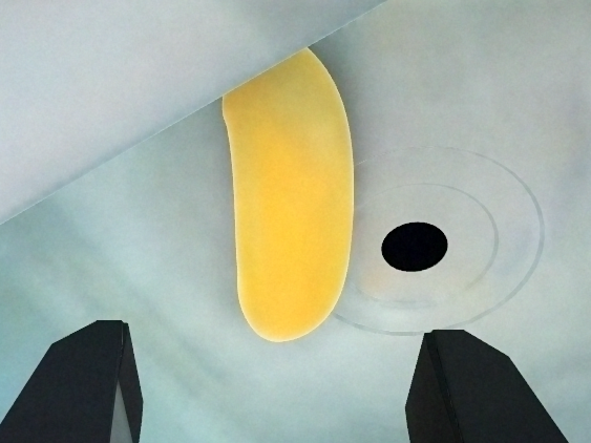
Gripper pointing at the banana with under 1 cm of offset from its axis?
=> No.
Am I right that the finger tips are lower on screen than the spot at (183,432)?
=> No.
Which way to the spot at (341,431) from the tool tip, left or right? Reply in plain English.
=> For the spot at (341,431), it's right.
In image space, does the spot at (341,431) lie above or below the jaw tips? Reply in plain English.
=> The spot at (341,431) appears below the jaw tips in the photo.
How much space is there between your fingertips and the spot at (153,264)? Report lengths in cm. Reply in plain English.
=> Around 7.7 cm to the spot at (153,264).
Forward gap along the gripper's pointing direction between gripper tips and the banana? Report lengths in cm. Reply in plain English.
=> About 3.3 cm.
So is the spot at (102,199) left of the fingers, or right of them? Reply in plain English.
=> Should be left.
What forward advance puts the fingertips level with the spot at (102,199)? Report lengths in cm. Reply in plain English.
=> The spot at (102,199) is 6.3 cm ahead.
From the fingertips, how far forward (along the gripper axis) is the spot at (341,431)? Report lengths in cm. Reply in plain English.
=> 5.8 cm ahead.
